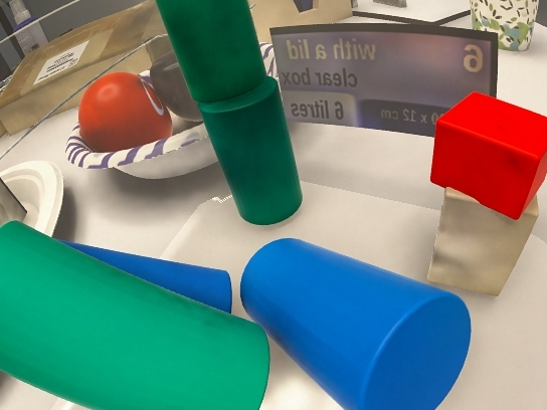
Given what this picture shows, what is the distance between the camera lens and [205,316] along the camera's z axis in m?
0.061

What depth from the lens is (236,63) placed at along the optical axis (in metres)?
0.103

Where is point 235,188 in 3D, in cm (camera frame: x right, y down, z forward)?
(-1.4, -0.6, 12.9)

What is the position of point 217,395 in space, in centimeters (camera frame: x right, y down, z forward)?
(-1.0, 3.2, 5.2)

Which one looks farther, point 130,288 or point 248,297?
point 248,297

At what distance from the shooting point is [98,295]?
50mm

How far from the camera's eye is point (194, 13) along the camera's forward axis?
0.089 m

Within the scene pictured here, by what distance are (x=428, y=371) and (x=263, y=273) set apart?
4.6 cm

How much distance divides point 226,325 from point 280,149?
0.072 metres

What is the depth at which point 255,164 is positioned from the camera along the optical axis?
118mm

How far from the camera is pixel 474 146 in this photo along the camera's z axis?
0.221 ft

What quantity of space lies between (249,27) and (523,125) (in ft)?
0.276

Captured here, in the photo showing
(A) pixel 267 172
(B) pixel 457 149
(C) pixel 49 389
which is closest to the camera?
(C) pixel 49 389

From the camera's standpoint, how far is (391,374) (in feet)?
0.153

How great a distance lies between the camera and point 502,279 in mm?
86

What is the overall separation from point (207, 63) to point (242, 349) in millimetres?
84

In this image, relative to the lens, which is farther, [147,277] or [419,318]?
[147,277]
